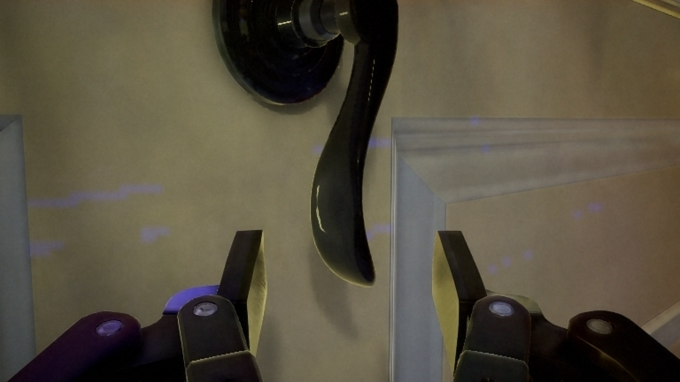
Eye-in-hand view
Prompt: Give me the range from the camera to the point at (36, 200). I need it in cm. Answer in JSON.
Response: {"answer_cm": 19}

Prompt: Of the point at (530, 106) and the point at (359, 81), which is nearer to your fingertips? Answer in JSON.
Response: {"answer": "point at (359, 81)"}

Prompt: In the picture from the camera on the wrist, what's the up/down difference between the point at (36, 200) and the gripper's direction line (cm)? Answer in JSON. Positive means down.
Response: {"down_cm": -1}

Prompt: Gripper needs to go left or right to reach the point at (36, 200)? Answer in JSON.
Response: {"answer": "left"}

